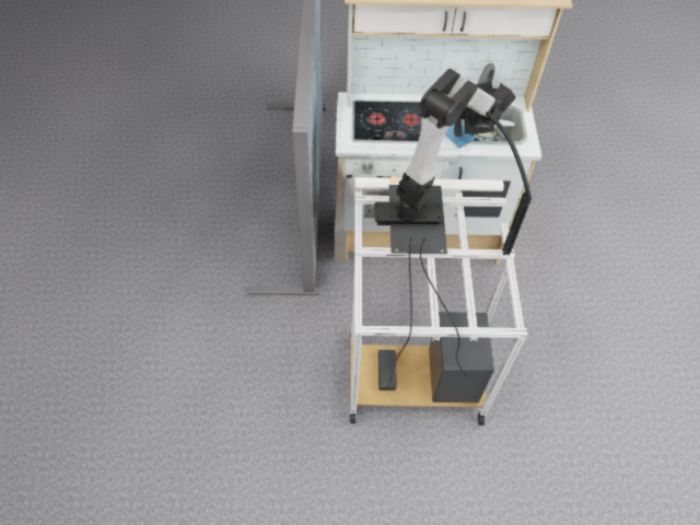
<question>Depth reading at the spot at (341, 468)?
(a) 7.2 ft (b) 3.3 ft (c) 4.9 ft</question>
<answer>a</answer>
<question>How much distance separates the camera from the spot at (234, 385)?
(a) 7.7 ft (b) 4.5 ft (c) 13.3 ft</question>
<answer>a</answer>
<question>If you stretched a string from the spot at (534, 209) straight to the spot at (695, 287), how long would it be?
(a) 2.3 ft (b) 5.0 ft</question>
<answer>a</answer>
<question>Based on this photo, what's the distance between the spot at (112, 517) and the spot at (234, 385)?
(a) 1.9 ft (b) 3.3 ft</question>
<answer>a</answer>
<question>I'd like the distance from the camera to the spot at (534, 209).
(a) 15.7 ft (b) 9.3 ft</question>
<answer>b</answer>
<question>Find the distance between the spot at (112, 517) and the camera.
(a) 6.9 ft (b) 43.8 ft (c) 23.6 ft (d) 12.8 ft</question>
<answer>a</answer>
<question>Assess if the spot at (695, 287) is at a larger distance from the camera than the spot at (656, 496).
(a) No (b) Yes</question>
<answer>b</answer>
<question>Depth reading at the spot at (164, 520)?
(a) 3.8 ft (b) 12.5 ft (c) 6.9 ft</question>
<answer>c</answer>
